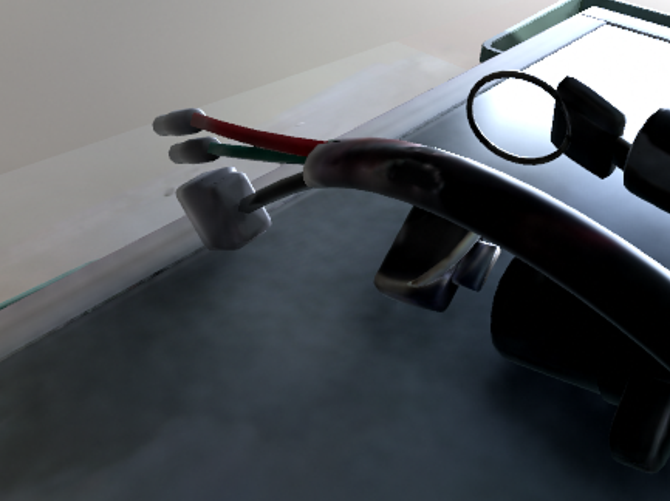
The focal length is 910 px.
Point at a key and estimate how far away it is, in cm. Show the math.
Pixel: (582, 119)
Opposite edges: (465, 105), (623, 134)
Span in pixels = sqrt((623 - 465)^2 + (134 - 105)^2) = 161 px
True span ≈ 3.8 cm
Distance from the camera = focal length * true span / span in pixels = 910 * 3.8 / 161 = 21.5 cm
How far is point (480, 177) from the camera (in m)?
0.098
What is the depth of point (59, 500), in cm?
12.5
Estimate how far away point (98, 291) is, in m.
0.163
